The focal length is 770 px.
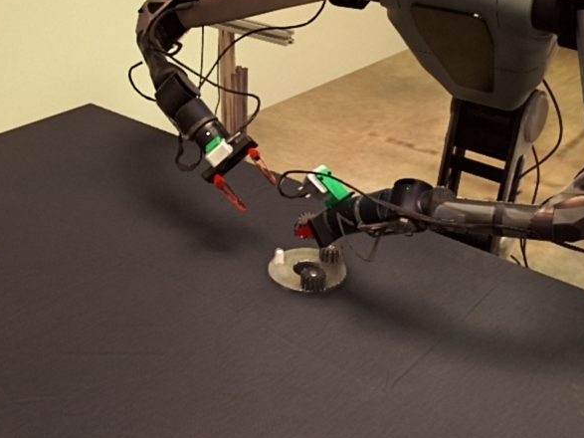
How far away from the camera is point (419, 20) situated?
139.9cm

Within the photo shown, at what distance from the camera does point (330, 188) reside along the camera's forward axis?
1.195 meters

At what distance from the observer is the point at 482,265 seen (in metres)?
1.384

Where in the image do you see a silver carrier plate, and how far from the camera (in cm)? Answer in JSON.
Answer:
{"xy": [281, 265], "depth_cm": 135.5}

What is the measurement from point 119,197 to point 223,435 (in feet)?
2.345

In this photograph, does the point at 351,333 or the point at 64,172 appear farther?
the point at 64,172

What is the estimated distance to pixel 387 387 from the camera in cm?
109.5

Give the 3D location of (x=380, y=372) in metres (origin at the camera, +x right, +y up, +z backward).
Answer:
(0.129, -0.225, -1.123)

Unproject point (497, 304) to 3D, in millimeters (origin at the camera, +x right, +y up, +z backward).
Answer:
(342, -141, -1280)

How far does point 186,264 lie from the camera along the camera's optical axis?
1366mm

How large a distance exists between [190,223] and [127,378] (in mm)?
455

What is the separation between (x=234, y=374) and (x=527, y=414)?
41.3cm

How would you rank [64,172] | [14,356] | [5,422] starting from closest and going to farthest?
[5,422], [14,356], [64,172]

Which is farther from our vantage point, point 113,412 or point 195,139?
point 195,139

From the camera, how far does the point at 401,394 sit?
42.64 inches

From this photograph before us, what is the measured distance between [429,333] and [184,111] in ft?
1.834

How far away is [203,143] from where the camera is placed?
132.6 cm

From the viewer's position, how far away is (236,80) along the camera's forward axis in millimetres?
2414
